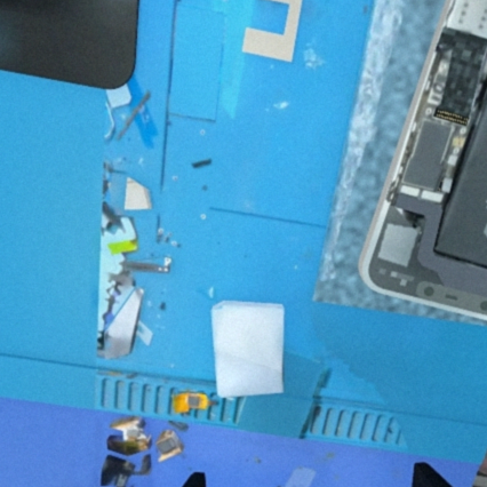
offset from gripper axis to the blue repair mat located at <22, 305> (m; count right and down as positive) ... (-0.13, -0.02)
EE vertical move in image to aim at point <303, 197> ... up
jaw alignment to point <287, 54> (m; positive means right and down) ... (-0.01, -0.12)
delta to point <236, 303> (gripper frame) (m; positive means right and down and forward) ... (-0.03, -0.02, 0.06)
